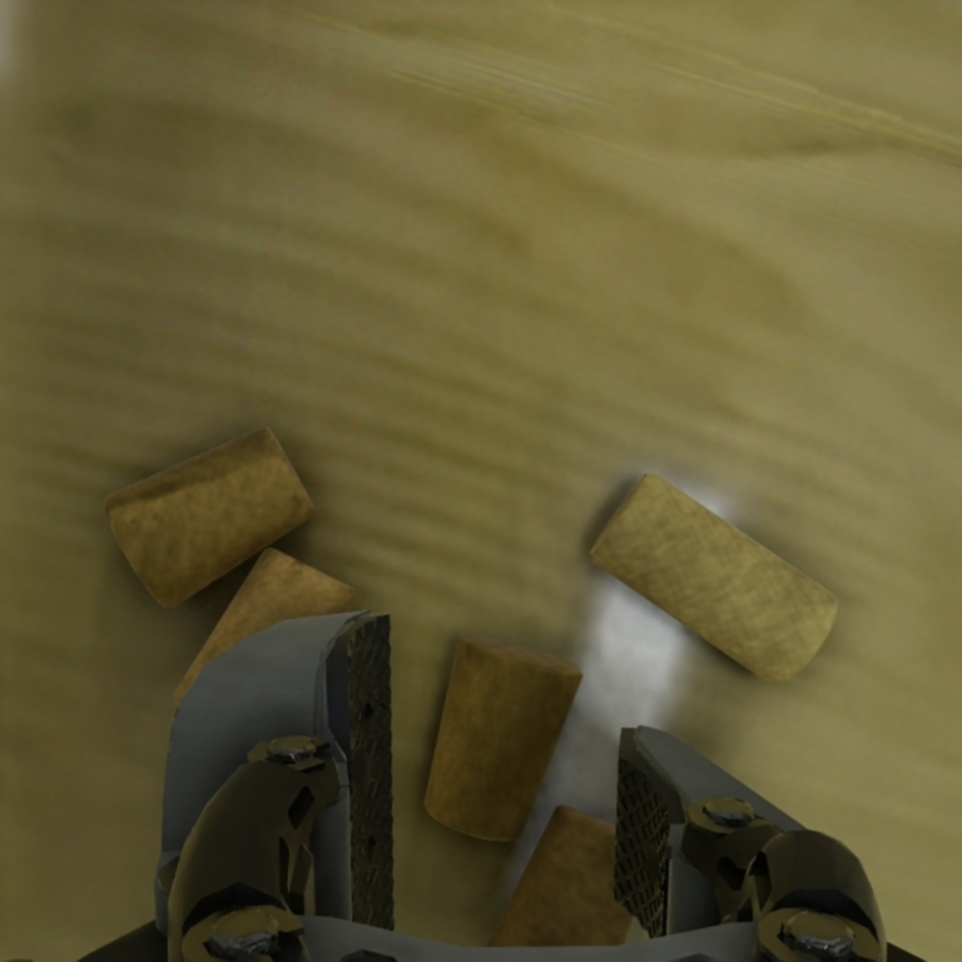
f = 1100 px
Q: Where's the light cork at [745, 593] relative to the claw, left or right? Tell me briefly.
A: Should be right.
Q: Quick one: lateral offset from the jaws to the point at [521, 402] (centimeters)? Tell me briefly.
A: Estimate: 0.4 cm to the right.
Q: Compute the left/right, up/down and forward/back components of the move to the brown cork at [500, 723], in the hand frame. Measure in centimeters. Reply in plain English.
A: 0.0 cm to the left, 0.3 cm up and 1.2 cm forward, gripper frame.
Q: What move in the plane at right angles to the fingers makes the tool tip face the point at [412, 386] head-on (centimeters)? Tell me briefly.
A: I'd say 1.6 cm to the left and 5.5 cm up.
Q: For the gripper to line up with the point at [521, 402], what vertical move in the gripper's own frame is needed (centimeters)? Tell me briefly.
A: I'd say 5.2 cm up.
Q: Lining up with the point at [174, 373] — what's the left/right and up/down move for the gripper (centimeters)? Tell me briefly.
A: Approximately 6.1 cm to the left and 5.8 cm up.
